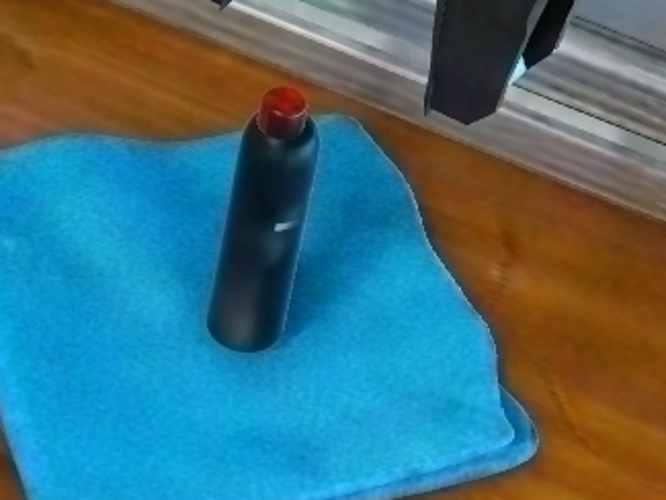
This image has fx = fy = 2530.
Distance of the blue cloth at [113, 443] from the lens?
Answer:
Estimated at 50.3 centimetres.
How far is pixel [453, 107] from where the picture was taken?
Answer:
That's 45.0 centimetres.
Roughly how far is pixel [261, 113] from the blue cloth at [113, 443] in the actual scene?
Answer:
roughly 7.3 centimetres
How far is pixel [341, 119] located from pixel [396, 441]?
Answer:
approx 9.6 centimetres
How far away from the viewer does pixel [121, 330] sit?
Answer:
52.4 centimetres from the camera.
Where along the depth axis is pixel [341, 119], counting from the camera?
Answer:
Depth: 57.9 centimetres.
